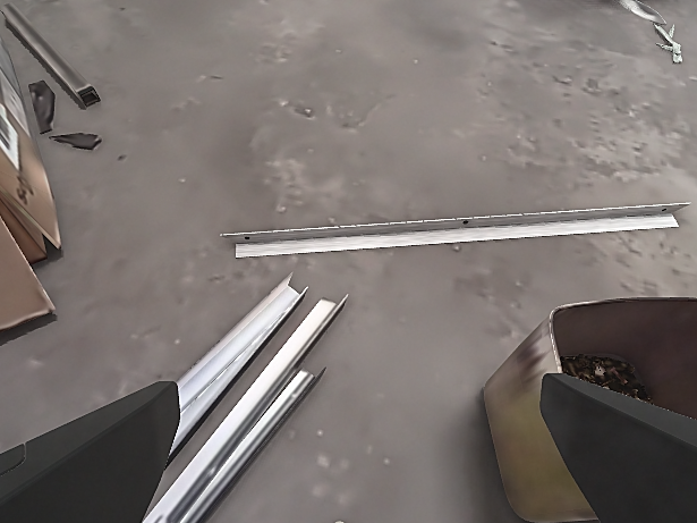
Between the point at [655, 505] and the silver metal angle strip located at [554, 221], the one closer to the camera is the point at [655, 505].
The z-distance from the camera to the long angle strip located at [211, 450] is 377 mm.
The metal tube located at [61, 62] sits 611 mm from the camera.
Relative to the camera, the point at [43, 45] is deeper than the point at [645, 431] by 554 mm.
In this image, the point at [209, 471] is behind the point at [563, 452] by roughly 269 mm.
